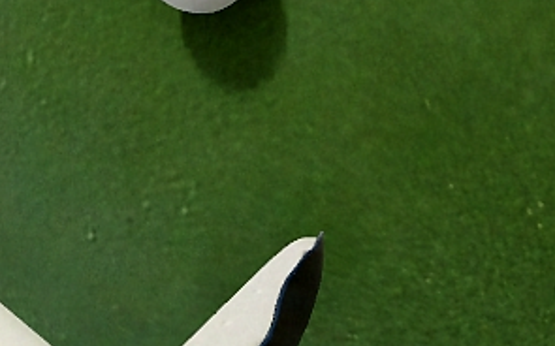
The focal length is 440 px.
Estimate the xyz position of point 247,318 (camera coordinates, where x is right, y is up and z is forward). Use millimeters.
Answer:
(-5, -28, 82)

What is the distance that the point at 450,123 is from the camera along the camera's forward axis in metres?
0.157

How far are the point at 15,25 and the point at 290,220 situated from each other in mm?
147

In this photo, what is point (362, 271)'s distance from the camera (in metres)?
0.165

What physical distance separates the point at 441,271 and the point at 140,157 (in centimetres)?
13.1

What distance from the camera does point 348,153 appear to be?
16.8 centimetres

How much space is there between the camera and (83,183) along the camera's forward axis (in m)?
0.202

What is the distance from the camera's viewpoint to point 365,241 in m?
0.165

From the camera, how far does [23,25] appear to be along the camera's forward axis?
0.699ft

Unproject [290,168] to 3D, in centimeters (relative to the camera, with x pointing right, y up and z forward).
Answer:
(0.7, 0.1, 17.5)

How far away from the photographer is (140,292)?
193 mm

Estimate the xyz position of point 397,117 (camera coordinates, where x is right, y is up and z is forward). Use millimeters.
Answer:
(47, 20, 163)

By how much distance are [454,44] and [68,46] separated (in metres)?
0.159

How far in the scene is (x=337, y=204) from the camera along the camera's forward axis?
0.169m

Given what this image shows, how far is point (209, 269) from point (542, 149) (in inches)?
5.39

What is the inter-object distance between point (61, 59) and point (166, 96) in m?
0.051

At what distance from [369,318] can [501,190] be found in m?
0.069

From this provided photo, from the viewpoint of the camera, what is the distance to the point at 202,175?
0.610ft
